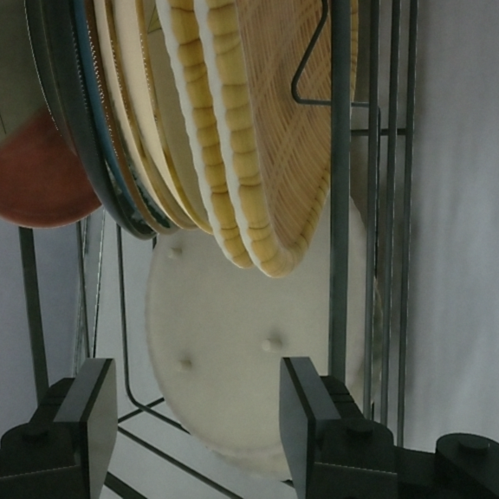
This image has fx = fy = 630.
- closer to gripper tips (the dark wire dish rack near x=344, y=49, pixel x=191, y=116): pixel x=191, y=116
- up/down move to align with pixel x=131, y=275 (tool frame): down: 63mm
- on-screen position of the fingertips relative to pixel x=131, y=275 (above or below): below
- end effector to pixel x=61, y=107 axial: 122mm
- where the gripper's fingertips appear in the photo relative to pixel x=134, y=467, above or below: above
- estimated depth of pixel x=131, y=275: 547mm
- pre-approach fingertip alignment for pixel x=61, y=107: left: 56mm and up: 73mm
